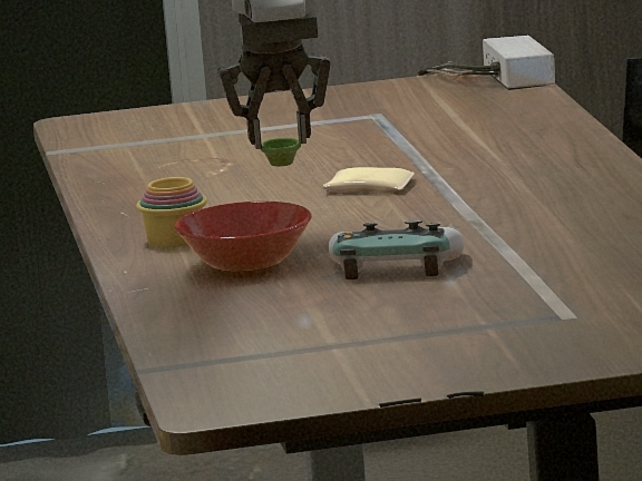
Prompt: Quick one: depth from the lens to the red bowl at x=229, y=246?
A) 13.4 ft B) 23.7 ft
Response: A)

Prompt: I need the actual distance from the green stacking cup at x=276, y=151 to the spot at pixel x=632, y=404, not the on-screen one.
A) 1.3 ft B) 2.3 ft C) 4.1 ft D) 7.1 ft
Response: B)

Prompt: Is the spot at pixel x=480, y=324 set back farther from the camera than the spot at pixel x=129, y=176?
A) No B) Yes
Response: A)

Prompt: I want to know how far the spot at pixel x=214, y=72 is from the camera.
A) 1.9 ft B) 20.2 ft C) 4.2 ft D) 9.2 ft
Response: B)

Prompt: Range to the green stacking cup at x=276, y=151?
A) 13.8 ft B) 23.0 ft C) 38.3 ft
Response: A)

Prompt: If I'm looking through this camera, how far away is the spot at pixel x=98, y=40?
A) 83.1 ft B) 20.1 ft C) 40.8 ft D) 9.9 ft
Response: B)

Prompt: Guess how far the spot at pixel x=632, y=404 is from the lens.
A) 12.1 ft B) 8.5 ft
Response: A)

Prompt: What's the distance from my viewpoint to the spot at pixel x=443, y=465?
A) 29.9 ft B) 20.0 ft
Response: B)

